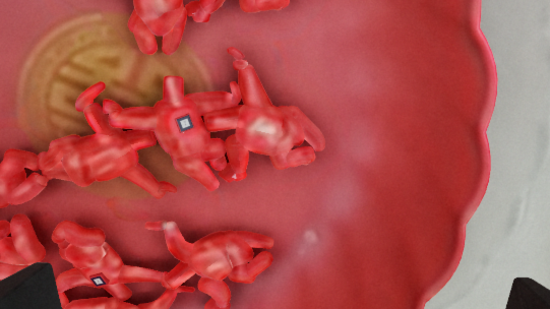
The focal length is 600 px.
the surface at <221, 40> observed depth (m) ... 0.22
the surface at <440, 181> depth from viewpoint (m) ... 0.20
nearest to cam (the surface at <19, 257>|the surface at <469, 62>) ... surface at <469, 62>
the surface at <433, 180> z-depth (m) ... 0.20
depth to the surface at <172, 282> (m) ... 0.23
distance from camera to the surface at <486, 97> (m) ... 0.18
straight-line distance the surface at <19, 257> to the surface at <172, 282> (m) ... 0.06
